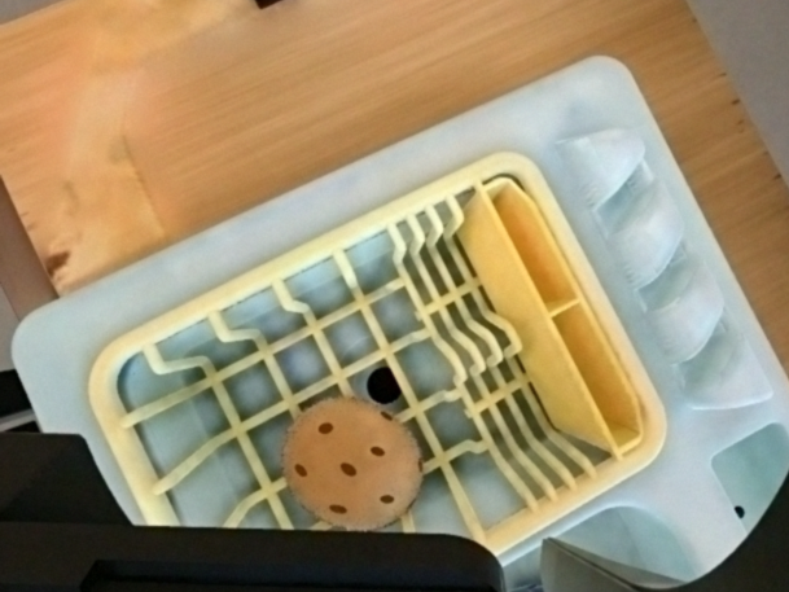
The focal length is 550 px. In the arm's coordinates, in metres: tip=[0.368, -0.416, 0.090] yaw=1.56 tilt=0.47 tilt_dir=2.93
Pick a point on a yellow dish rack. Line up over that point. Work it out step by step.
Yellow dish rack: pixel (503, 245)
Spot straight below the gripper: (412, 466)
Offset right in the picture ≈ 0.032 m
Offset up in the picture ≈ 0.089 m
Picture right, in the arm's axes = (cos(yaw), sin(yaw)) = (cos(1.56), sin(1.56)) = (0.011, 1.000)
Picture up, in the arm's axes = (-sin(yaw), cos(yaw)) = (-1.000, 0.011)
Move = offset right × picture right + offset up × picture up = 0.032 × (0.011, 1.000) + 0.089 × (-1.000, 0.011) = (-0.089, 0.033) m
Goal = tip + move = (0.368, -0.416) + (-0.089, 0.033) = (0.279, -0.383) m
Length of the move = √((-0.089)² + 0.033²) = 0.095 m
Already lined up (within 0.02 m)? 0.095 ≥ 0.02, so no
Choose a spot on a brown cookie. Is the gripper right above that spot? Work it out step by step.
Brown cookie: pixel (343, 444)
Spot straight below the gripper: (412, 466)
Offset right in the picture ≈ -0.027 m
Offset up in the picture ≈ 0.011 m
Picture right, in the arm's axes = (cos(yaw), sin(yaw)) = (cos(1.56), sin(1.56)) = (0.011, 1.000)
Picture up, in the arm's axes = (-sin(yaw), cos(yaw)) = (-1.000, 0.011)
Move = offset right × picture right + offset up × picture up = -0.027 × (0.011, 1.000) + 0.011 × (-1.000, 0.011) = (-0.011, -0.027) m
Goal = tip + move = (0.368, -0.416) + (-0.011, -0.027) = (0.357, -0.443) m
Length of the move = √((-0.011)² + (-0.027)²) = 0.029 m
Lined up (within 0.02 m)? 0.029 ≥ 0.02, so no
